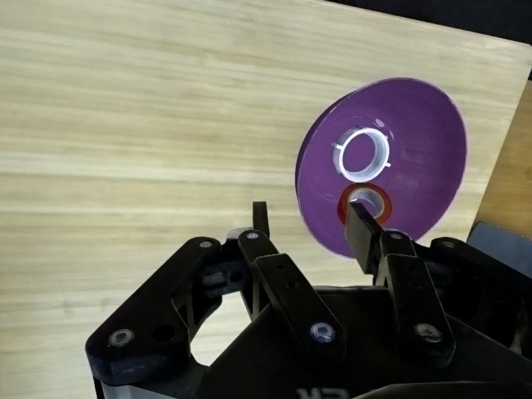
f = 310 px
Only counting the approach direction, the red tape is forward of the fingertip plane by fourteen centimetres.
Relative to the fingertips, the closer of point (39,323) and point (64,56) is point (64,56).
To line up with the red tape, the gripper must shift right.
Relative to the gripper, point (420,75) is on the right.
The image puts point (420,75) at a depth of thirty-one centimetres.
